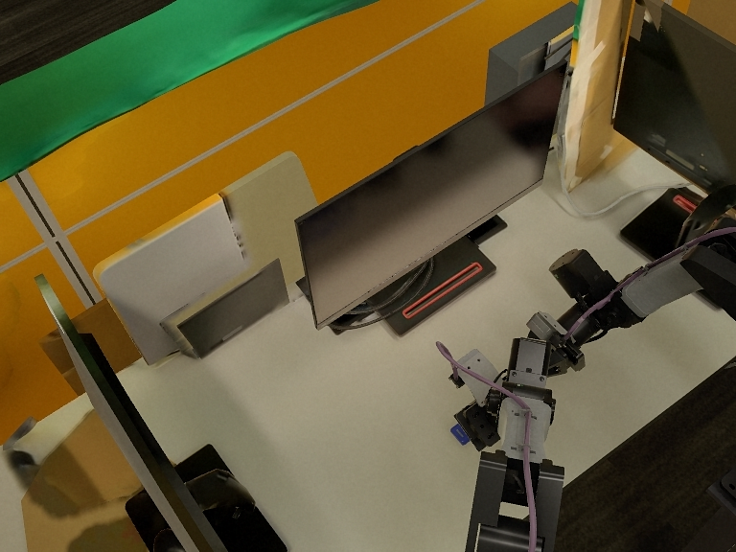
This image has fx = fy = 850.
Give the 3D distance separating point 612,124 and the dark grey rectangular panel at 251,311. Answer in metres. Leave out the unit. 0.77
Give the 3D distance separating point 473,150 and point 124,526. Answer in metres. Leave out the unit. 0.80
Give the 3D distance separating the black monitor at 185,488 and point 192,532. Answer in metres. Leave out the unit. 0.13
